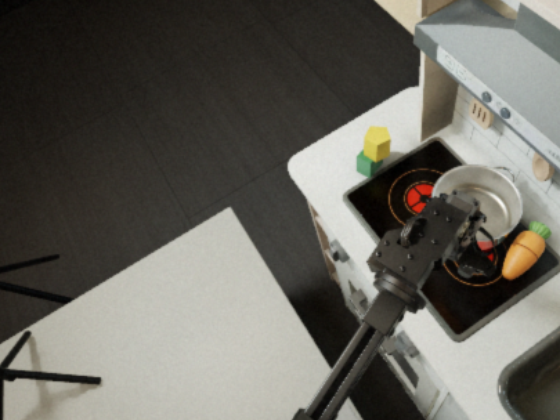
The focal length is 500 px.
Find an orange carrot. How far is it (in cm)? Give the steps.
Pixel: (523, 257)
Edges: (502, 274), (528, 248)
Size in the image = √((528 − 502)² + (274 − 248)²) = 37 px
Real size ≈ 4.8 cm
Distance = focal length × real size ÷ size in the image = 500 × 4.8 ÷ 37 = 64.9 cm
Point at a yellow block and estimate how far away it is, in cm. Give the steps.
Pixel: (375, 149)
Edges: (377, 125), (377, 161)
Size in the image = 161 − 125 = 36 px
Real size ≈ 5.4 cm
Distance = focal length × real size ÷ size in the image = 500 × 5.4 ÷ 36 = 75.0 cm
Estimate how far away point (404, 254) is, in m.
0.417
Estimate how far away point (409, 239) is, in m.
0.422
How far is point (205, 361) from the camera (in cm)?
80.9
